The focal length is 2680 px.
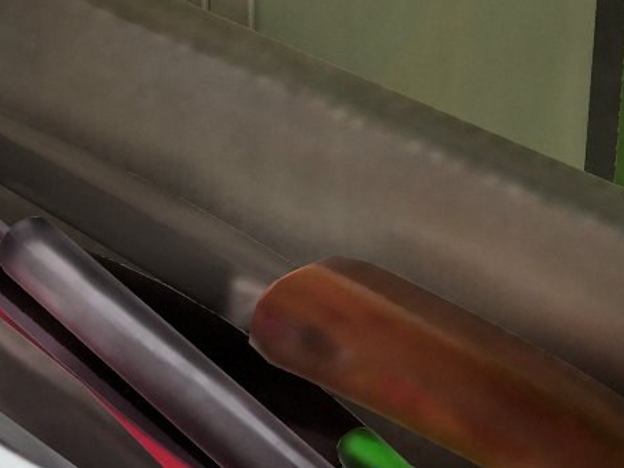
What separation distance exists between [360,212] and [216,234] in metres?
0.031

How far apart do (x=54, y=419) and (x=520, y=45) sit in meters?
0.218

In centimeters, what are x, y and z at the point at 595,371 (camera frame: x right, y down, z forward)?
(5.3, 2.6, 50.2)

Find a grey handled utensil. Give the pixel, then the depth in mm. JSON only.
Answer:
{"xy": [182, 386], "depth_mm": 496}

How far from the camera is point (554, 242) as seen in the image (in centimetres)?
49.7

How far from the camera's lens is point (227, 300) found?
511 mm

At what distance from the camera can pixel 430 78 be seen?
2.098 ft

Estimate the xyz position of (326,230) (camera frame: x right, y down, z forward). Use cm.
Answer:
(0.3, -0.1, 53.9)

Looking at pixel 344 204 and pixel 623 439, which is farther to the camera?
pixel 344 204

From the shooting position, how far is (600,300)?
0.494 meters

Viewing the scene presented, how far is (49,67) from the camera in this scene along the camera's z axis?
0.580m

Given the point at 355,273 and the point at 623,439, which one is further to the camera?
the point at 355,273

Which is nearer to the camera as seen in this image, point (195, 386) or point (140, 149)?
point (195, 386)

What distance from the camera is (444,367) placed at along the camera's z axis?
480mm

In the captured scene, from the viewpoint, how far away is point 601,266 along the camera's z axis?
49.1 cm

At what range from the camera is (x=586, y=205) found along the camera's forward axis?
493 mm

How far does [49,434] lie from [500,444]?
0.082 metres

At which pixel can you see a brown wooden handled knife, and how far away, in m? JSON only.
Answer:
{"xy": [364, 338], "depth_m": 0.486}

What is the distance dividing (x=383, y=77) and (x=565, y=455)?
0.175m
